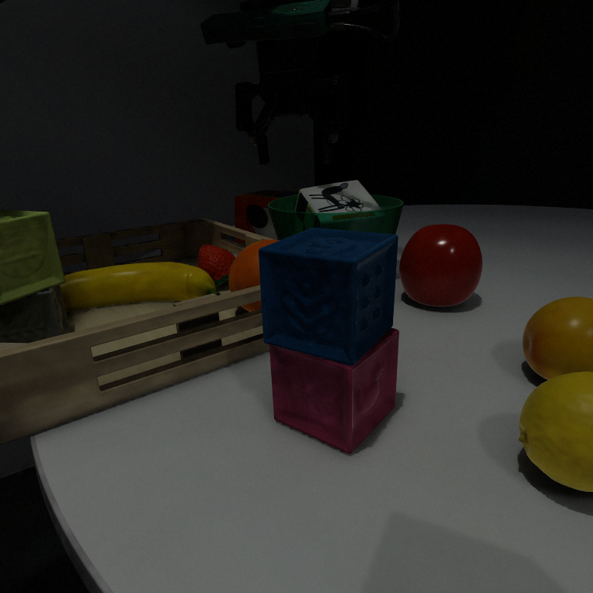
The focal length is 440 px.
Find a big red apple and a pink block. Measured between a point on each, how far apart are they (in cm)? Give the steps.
Big red apple: pixel (449, 253), depth ≈ 38.8 cm
Pink block: pixel (343, 415), depth ≈ 23.0 cm
Gap across the image ≈ 14.9 cm
Depth gap = 38.8 - 23.0 = 15.8 cm
Straight-line distance = sqrt(gap across the image^2 + depth gap^2) = sqrt(14.9^2 + 15.8^2) = 21.7 cm
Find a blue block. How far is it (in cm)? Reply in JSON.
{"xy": [320, 316], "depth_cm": 21.5}
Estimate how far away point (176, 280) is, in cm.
42.7
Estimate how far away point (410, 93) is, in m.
1.349
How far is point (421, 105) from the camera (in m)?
1.324
